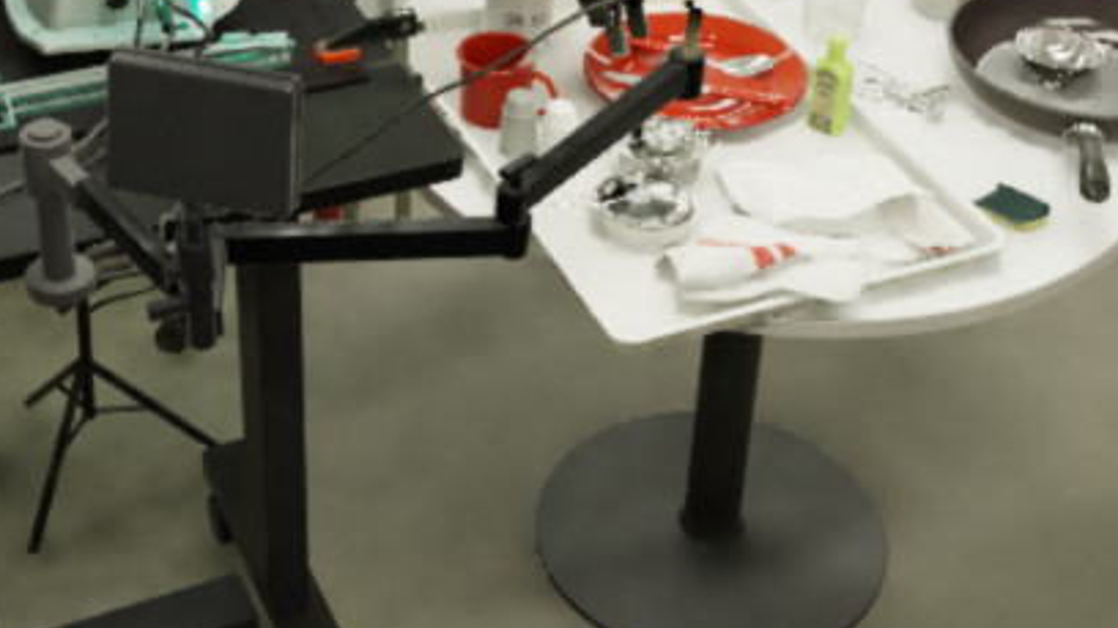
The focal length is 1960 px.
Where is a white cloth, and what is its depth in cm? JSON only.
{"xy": [922, 228], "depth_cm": 200.9}
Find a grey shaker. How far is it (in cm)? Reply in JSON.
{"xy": [516, 138], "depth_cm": 210.2}
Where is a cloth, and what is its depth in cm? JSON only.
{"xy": [733, 270], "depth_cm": 188.4}
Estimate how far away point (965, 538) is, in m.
2.689
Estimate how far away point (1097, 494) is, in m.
2.772
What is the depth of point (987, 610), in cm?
257.9
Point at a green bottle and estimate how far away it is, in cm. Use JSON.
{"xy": [834, 80], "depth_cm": 213.8}
